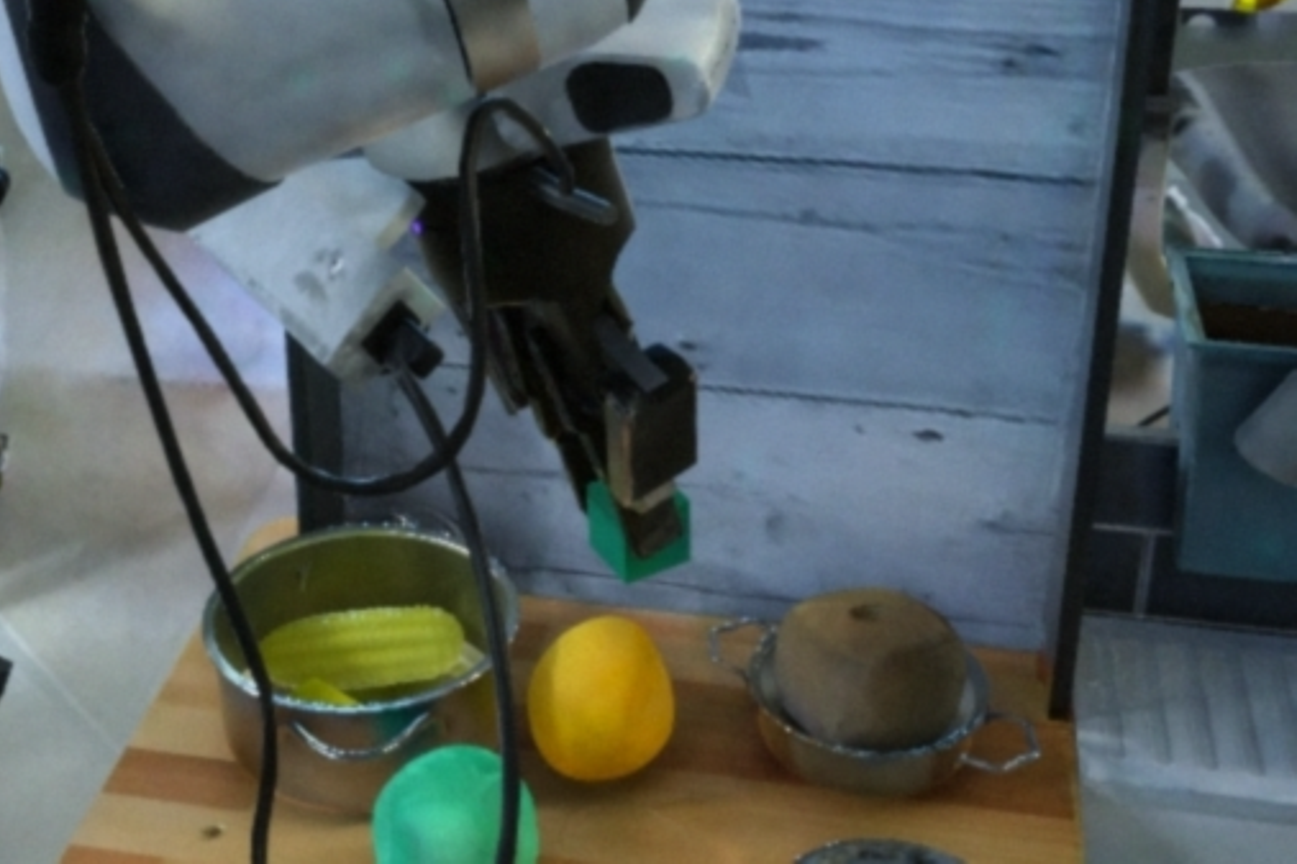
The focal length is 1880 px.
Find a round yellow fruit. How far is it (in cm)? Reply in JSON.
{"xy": [613, 698], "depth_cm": 75.8}
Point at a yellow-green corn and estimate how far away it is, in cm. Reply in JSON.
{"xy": [329, 649], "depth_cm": 82.7}
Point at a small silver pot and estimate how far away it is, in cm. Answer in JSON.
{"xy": [847, 762], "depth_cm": 76.4}
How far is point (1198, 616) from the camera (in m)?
0.869
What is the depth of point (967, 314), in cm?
80.2
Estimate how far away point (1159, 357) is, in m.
2.318
